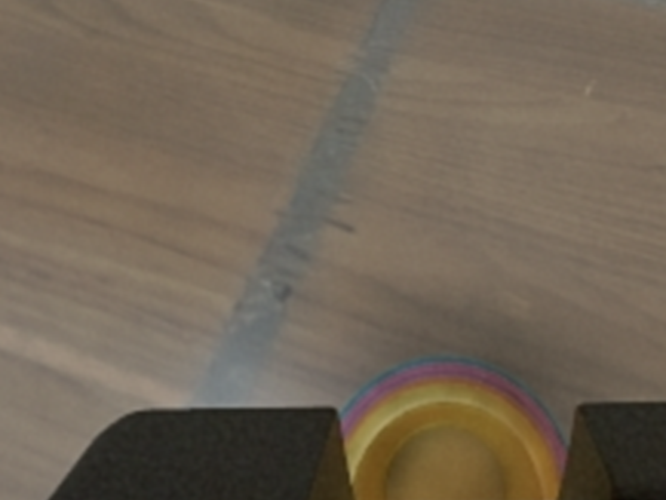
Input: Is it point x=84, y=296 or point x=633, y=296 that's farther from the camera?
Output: Point x=84, y=296.
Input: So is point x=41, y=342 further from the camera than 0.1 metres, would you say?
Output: Yes.
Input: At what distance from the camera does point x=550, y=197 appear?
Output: 0.226 metres.
